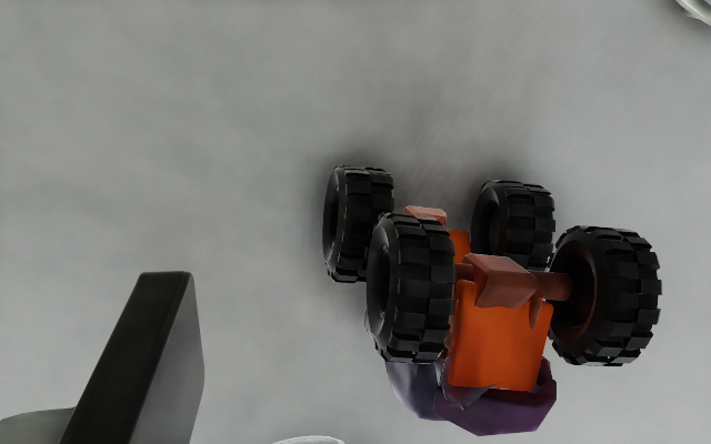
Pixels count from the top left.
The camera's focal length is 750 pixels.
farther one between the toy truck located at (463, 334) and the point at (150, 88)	the point at (150, 88)
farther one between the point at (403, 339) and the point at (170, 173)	the point at (170, 173)
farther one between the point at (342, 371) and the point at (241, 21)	the point at (342, 371)
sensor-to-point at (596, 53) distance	0.188 meters
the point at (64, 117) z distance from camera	0.167 meters
